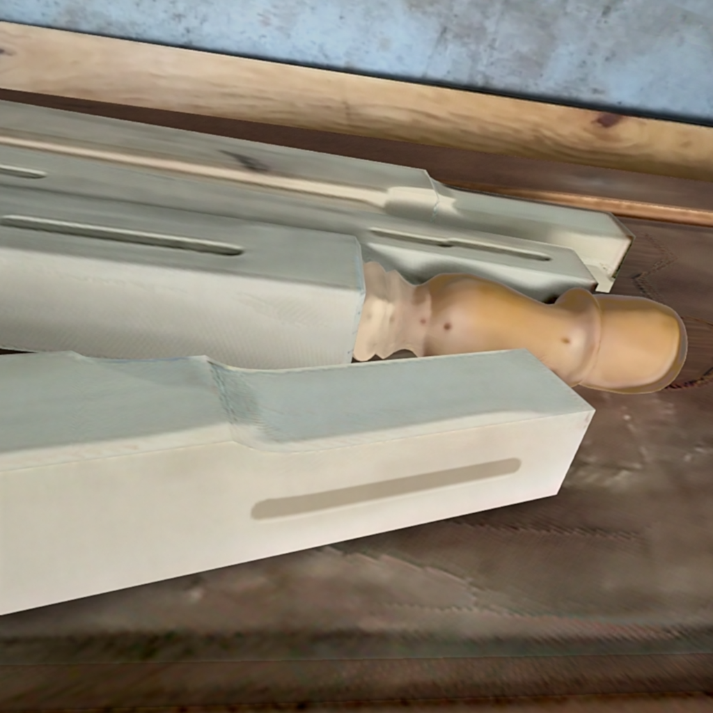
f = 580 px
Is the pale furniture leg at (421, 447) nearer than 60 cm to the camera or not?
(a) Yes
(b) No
a
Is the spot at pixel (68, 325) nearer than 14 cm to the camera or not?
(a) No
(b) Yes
a
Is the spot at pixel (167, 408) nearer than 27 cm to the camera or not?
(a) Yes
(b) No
a
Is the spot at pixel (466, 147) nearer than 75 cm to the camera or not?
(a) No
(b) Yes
a
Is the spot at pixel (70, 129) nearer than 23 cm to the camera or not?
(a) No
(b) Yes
a
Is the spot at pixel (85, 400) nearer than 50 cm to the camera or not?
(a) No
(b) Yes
b
